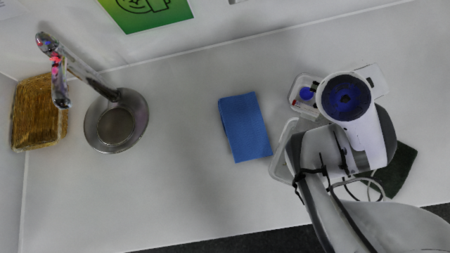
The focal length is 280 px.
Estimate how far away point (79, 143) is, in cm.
87.1
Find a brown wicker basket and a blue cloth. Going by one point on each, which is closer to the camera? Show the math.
Brown wicker basket: pixel (39, 108), depth ≈ 93.0 cm
Blue cloth: pixel (245, 131), depth ≈ 77.2 cm
Comparison: 77.2 < 93.0
Closer to the camera: blue cloth
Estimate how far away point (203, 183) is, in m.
0.768
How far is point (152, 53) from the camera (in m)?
0.884
